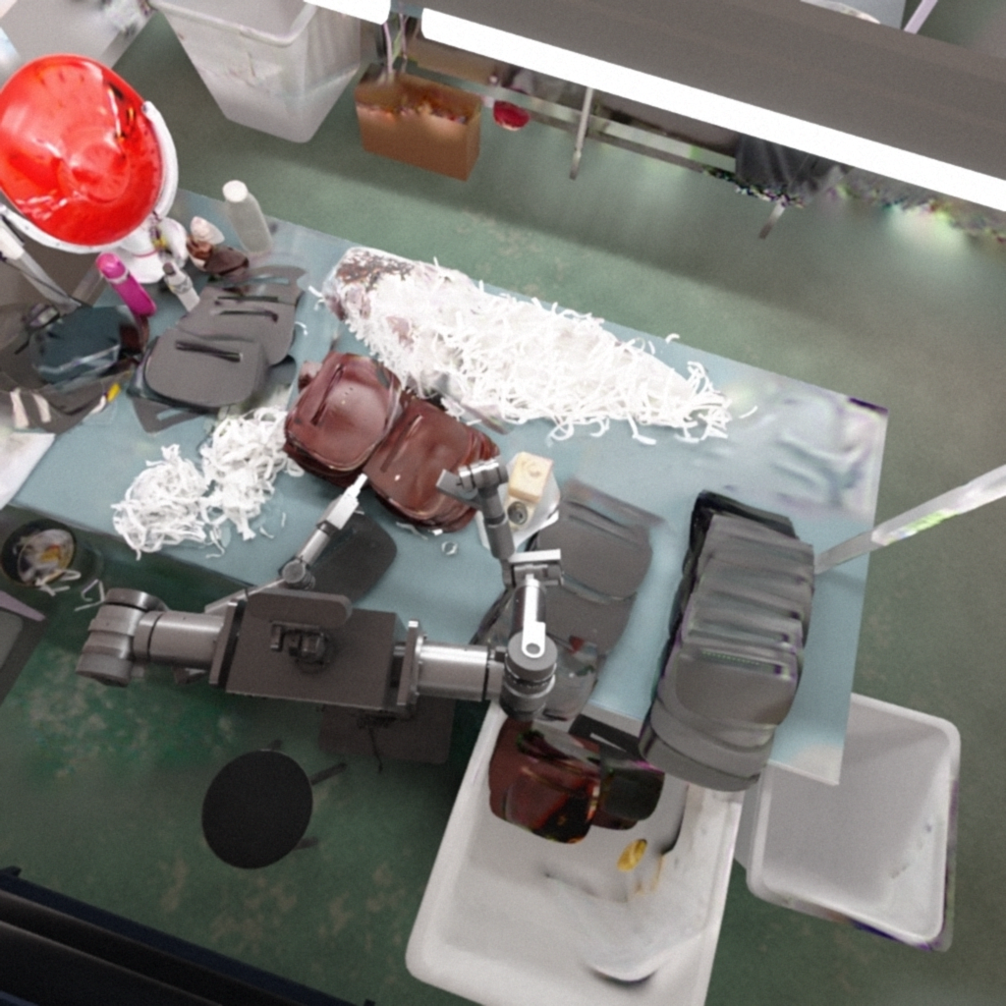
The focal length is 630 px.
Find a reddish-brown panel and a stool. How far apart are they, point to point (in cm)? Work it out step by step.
Reddish-brown panel: at (444, 445), depth ≈ 183.6 cm
Stool: at (268, 816), depth ≈ 184.6 cm
Offset across the image ≈ 120.4 cm
Depth offset = 184.6 − 183.6 = 1.0 cm
Straight-line distance = √(offset across the image² + depth offset²) = √(120.4² + 1.0²) = 120.4 cm
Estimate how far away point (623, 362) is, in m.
2.006
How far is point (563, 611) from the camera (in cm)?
176.2
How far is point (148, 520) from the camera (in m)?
1.761
